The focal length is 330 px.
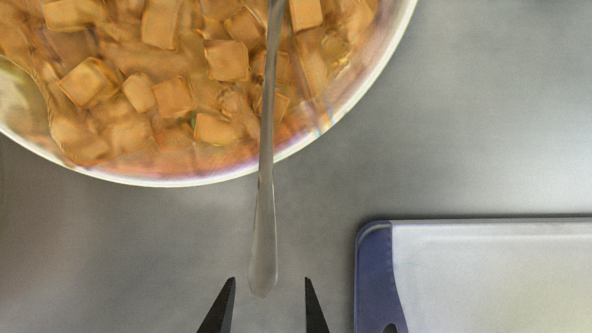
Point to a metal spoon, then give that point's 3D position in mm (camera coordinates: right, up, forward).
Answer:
[262,276], at (-17, -55, 166)

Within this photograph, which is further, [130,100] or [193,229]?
[193,229]

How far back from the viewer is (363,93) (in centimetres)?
16.2

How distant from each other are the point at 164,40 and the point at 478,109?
18.8 centimetres

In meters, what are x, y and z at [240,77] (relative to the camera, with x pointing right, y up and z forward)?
(-0.028, 0.045, 0.165)

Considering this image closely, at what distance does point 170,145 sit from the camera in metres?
0.177

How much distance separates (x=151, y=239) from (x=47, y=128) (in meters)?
0.091

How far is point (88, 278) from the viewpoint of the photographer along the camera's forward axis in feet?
0.738

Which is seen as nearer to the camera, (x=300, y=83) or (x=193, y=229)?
(x=300, y=83)

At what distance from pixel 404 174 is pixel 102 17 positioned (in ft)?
0.614

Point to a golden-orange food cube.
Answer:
(302, 11)

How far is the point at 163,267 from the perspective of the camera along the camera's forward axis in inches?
8.82

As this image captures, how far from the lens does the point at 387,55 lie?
15.9 cm

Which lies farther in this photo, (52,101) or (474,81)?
(474,81)

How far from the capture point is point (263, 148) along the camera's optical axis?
0.535 ft

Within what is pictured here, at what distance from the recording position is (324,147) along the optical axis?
21.3cm

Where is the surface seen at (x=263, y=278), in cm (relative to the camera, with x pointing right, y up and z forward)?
(-1.6, -5.6, 16.6)

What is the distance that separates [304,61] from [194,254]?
14.4 cm

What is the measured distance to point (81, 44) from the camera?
0.163 m
